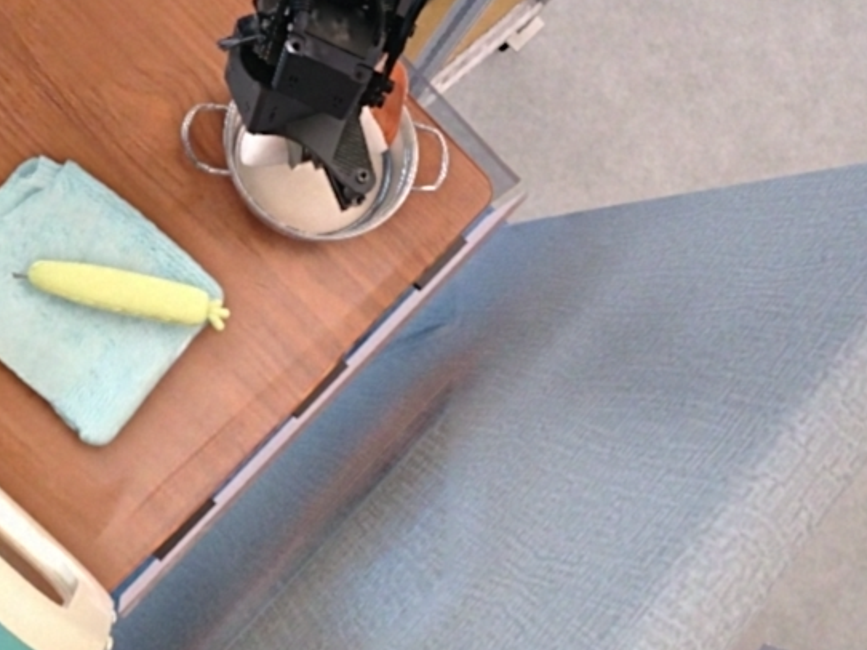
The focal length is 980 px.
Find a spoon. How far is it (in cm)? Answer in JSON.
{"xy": [149, 290], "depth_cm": 47.6}
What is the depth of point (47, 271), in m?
0.467
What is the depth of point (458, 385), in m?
0.578
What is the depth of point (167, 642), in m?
0.573
